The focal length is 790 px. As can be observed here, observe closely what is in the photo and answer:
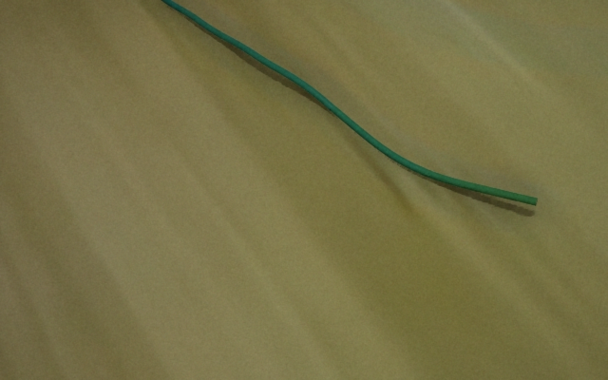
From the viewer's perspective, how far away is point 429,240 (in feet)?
0.761

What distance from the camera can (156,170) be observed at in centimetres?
25.6

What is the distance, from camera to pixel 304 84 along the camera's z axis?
0.858 feet

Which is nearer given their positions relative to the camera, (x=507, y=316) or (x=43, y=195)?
(x=507, y=316)

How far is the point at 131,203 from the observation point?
0.250m

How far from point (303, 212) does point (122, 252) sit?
57 mm

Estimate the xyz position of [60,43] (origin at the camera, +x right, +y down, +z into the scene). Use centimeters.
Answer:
(-9.0, -5.4, 29.2)

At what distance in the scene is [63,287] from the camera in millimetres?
237

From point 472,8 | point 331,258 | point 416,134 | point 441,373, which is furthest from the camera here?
point 472,8

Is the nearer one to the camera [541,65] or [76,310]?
[76,310]

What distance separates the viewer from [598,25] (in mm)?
268

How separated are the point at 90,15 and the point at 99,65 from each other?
0.026 m

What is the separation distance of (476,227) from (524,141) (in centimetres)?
3.5

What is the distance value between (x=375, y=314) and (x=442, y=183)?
0.048 meters

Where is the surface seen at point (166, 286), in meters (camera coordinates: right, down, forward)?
(-0.041, 0.029, 0.233)

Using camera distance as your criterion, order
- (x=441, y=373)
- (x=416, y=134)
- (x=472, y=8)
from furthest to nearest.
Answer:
(x=472, y=8), (x=416, y=134), (x=441, y=373)

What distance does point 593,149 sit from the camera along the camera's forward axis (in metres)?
0.242

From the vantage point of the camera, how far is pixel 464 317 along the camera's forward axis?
0.218 metres

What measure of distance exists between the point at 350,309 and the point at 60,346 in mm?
84

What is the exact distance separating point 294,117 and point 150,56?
0.200 ft

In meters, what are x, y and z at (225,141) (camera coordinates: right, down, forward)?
(-0.026, -0.016, 0.259)

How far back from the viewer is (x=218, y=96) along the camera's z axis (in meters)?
0.270

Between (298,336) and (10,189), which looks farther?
(10,189)
